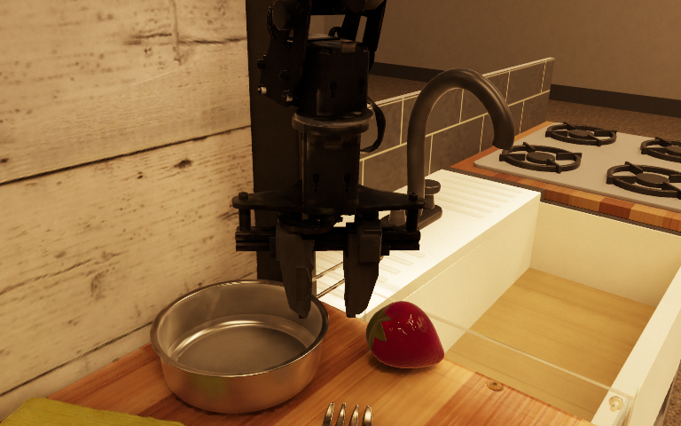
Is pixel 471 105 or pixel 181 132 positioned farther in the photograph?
pixel 471 105

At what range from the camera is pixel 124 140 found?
31.0 cm

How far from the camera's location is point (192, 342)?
0.355 metres

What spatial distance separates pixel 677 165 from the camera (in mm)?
697

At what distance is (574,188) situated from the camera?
62.6cm

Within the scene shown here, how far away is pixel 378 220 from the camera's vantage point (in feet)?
1.003

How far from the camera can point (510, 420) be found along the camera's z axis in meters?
0.300

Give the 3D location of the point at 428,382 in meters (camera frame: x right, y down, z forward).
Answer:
(0.050, 0.095, 0.327)

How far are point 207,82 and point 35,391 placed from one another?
19.4cm

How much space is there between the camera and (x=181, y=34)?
1.056 ft

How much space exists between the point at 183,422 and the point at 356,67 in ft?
0.641

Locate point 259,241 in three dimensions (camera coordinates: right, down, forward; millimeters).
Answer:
(-42, 15, 304)

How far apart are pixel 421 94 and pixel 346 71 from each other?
0.762 ft

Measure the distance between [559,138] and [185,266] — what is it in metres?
0.597

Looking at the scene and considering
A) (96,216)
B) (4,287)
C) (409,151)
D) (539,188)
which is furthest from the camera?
(539,188)

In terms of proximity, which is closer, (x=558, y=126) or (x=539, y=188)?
(x=539, y=188)

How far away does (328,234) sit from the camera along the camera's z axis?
0.989ft
